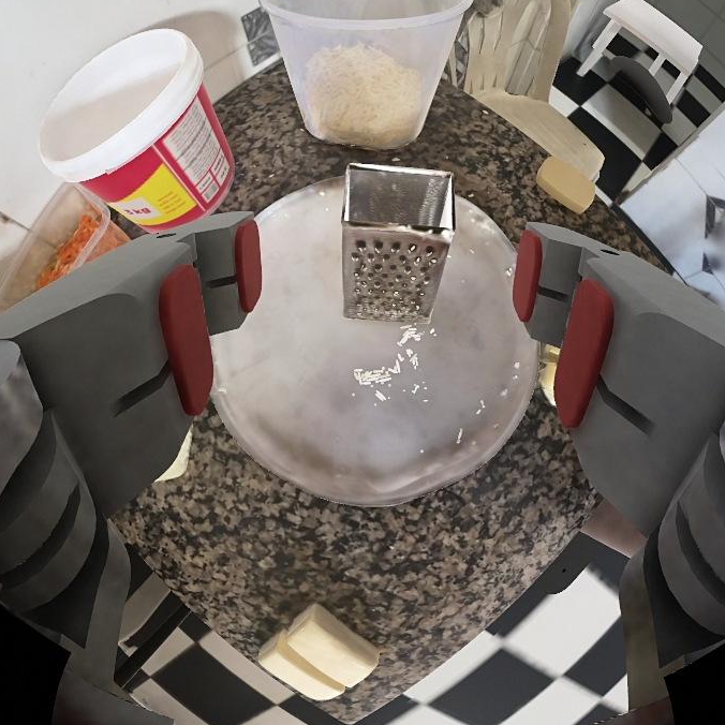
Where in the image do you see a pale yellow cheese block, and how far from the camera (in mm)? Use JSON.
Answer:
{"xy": [551, 181], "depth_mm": 370}

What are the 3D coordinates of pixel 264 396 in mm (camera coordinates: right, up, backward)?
(-99, -34, -365)

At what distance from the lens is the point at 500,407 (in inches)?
13.98

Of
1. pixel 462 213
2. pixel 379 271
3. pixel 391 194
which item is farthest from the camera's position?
pixel 462 213

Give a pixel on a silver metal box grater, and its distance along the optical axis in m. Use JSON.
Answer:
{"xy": [390, 275], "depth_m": 0.263}

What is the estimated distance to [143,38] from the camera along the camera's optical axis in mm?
233

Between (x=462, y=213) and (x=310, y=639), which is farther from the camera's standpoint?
(x=462, y=213)

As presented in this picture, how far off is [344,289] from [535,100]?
101.6 centimetres

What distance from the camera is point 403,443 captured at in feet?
1.168

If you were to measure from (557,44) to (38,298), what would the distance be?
116.7 centimetres

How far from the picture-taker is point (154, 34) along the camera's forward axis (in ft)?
0.762

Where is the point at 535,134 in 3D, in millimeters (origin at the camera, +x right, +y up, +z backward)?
(472, 622, -806)

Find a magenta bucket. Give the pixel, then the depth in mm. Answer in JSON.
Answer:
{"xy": [106, 115], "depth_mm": 296}

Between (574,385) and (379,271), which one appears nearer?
(574,385)

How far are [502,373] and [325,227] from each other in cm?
24.4

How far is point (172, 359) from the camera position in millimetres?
64

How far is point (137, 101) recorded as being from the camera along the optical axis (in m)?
0.313

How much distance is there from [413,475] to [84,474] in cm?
32.9

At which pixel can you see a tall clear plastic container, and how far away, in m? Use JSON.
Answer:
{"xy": [401, 34], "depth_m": 0.211}

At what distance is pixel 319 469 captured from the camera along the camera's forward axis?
1.161 feet

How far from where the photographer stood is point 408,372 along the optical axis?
36.4 centimetres
